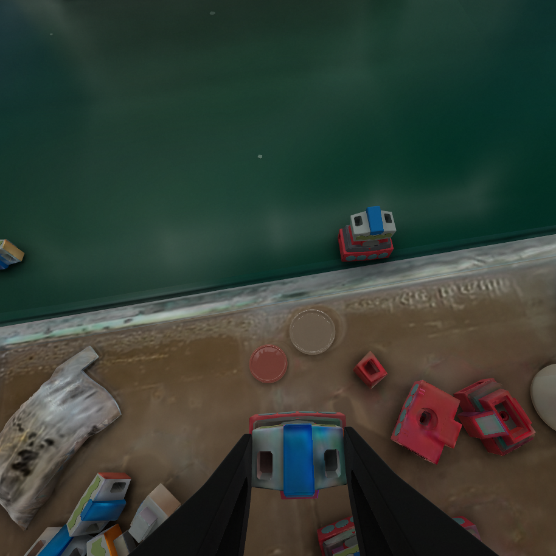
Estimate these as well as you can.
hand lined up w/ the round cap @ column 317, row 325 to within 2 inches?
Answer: yes
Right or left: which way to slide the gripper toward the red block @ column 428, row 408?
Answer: right
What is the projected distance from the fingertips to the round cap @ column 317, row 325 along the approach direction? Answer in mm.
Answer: about 138 millimeters
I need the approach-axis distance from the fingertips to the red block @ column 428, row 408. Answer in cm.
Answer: about 7.3 centimeters
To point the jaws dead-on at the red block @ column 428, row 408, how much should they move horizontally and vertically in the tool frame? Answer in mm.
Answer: right: 96 millimeters / down: 46 millimeters
